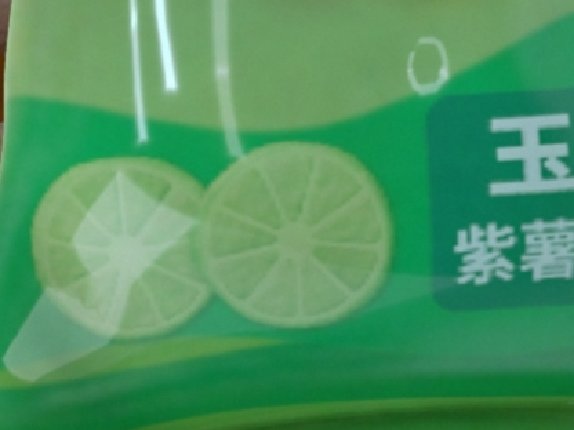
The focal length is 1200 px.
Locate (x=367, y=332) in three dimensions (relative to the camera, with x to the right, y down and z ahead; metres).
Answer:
(0.011, 0.016, 0.162)

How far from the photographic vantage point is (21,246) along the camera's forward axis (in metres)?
0.159

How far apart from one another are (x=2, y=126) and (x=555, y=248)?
0.204 meters

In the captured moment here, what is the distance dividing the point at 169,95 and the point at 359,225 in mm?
30

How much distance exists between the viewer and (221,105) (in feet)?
0.490

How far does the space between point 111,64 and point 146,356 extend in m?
0.040

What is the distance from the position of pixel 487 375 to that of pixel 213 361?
0.129ft

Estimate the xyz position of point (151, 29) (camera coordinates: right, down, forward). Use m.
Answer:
(-0.017, -0.023, 0.148)

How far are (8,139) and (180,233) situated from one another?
27mm

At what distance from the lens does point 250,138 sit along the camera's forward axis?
151 mm

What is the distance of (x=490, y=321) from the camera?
163mm

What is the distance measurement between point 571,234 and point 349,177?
0.101ft

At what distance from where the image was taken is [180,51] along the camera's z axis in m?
0.148

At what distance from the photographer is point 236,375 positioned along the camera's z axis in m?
0.166

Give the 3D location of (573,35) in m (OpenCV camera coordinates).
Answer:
(0.038, -0.024, 0.158)

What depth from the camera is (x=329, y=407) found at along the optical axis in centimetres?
17.7

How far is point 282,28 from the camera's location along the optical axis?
14.9 cm

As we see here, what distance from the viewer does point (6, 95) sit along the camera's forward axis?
16.3cm
